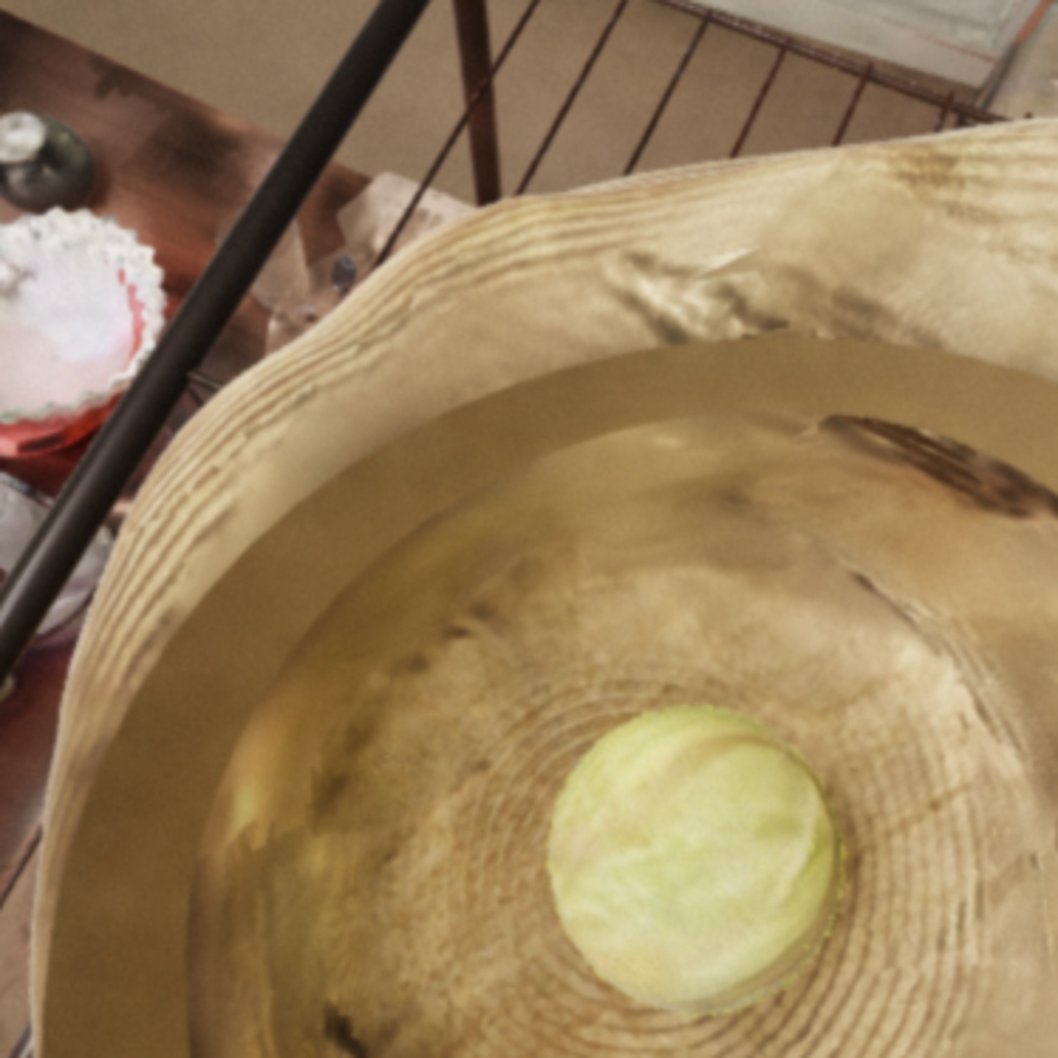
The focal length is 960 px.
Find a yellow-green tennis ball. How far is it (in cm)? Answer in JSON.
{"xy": [722, 889], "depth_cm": 18.2}
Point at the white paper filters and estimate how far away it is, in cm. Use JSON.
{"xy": [24, 340], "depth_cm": 62.3}
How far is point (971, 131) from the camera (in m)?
0.179
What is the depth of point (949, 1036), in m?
0.224
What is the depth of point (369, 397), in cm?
18.9
